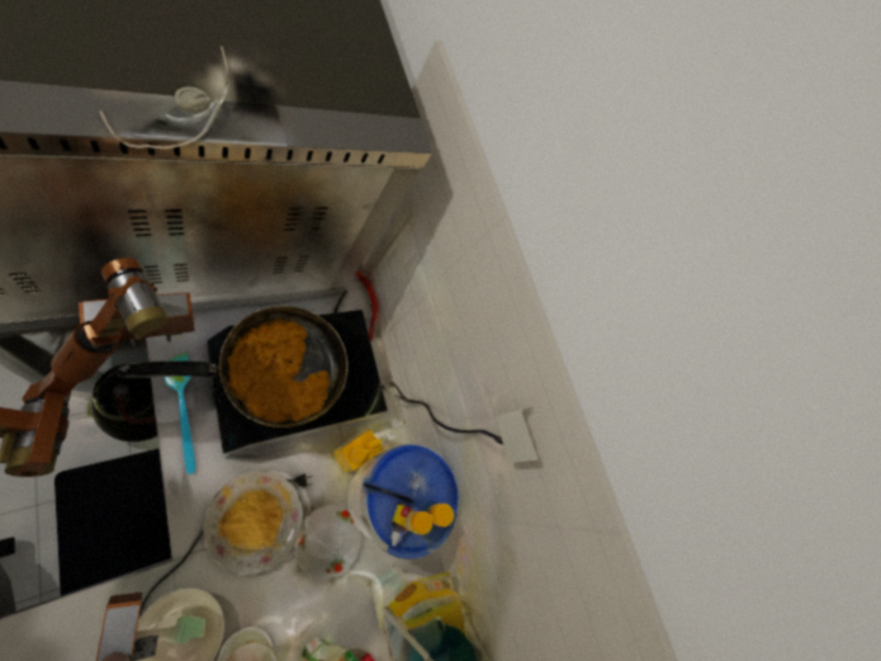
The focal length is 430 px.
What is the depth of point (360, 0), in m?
0.797
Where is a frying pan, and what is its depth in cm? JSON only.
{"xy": [323, 353], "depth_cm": 101.6}
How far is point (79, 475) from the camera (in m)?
1.373
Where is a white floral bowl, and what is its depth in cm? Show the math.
Location: (339, 537)
Edges: (299, 533), (358, 551)
Size in pixels = √((358 - 299)² + (551 - 533)²) = 62 px
Physical size ≈ 14.6 cm
Distance = focal length × physical size / size in pixels = 430 × 14.6 / 62 = 101.3 cm
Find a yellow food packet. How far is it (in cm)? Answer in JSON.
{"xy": [412, 599], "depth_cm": 87.9}
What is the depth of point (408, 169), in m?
0.758
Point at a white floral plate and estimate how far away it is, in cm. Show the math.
Location: (256, 560)
Edges: (220, 489), (286, 556)
Size in pixels = √((286 - 220)² + (556 - 489)²) = 94 px
Physical size ≈ 20.5 cm
Distance = focal length × physical size / size in pixels = 430 × 20.5 / 94 = 93.8 cm
